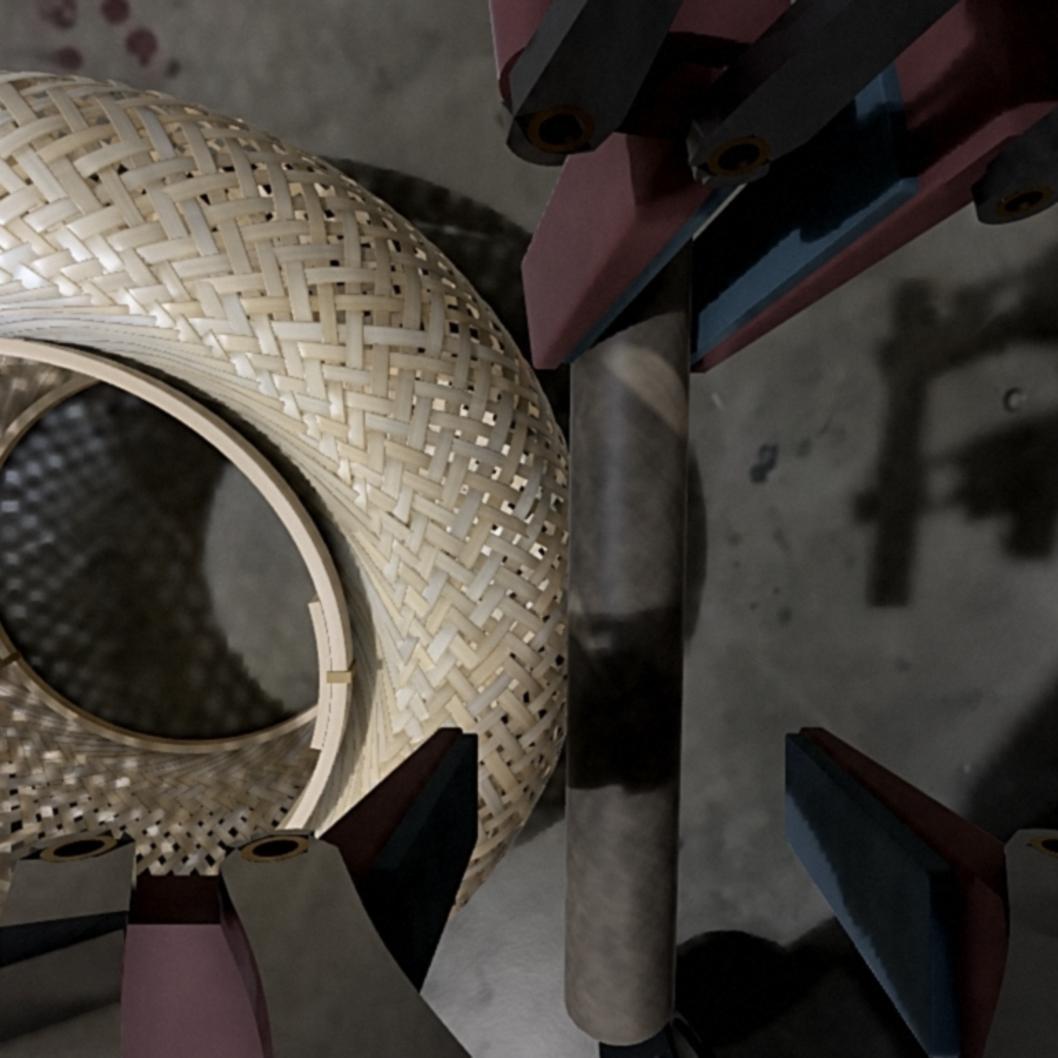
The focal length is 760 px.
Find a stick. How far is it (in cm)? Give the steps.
Location: (604, 863)
Endpoints: (567, 638), (684, 641)
Span in the image = √((684 - 567)² + (641 - 638)²) = 117 px
Real span ≈ 2.2 cm
Distance from the camera = focal length × real span / span in the image = 760 × 2.2 / 117 = 14.3 cm
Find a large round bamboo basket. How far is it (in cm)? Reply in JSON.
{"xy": [334, 400], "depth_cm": 27.6}
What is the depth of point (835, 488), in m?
0.50
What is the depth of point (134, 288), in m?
0.26
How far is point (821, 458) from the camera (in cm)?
49.4
